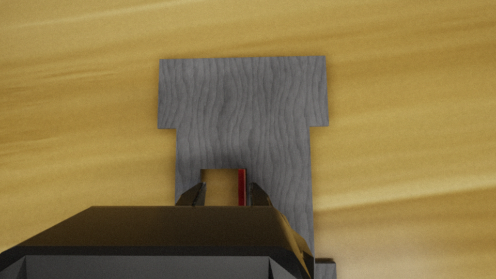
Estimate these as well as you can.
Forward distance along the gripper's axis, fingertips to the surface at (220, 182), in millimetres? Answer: 26
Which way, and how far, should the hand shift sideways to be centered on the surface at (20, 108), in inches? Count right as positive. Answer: -6.1
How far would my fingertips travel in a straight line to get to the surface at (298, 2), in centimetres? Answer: 14.6
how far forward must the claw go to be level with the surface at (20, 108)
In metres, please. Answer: 0.063
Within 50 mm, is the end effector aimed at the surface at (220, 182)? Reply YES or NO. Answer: YES
